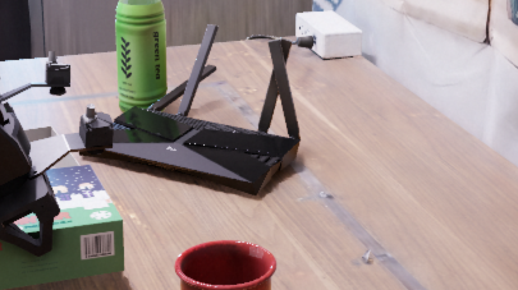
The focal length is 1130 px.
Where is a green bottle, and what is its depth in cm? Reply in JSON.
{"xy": [140, 53], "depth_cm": 157.3}
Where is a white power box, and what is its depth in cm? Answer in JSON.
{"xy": [342, 41], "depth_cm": 187.9}
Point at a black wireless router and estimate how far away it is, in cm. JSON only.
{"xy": [145, 139], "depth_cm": 144.6}
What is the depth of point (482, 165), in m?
1.45
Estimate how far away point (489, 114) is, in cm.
154.3
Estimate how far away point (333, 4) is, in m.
2.14
